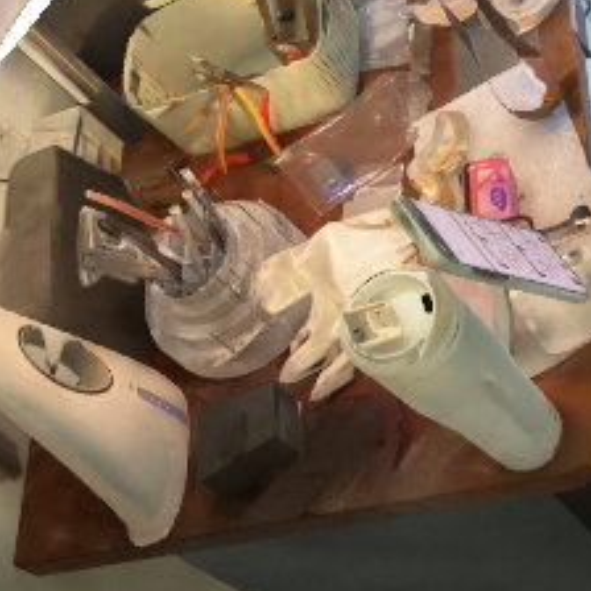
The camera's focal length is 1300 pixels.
**Question:** How much is the width of the black box at (246, 439)?
**Answer:** 94 millimeters

**Question:** The white desk lamp at (80, 412) is how far from the black box at (246, 439)?
**Answer:** 140 millimeters

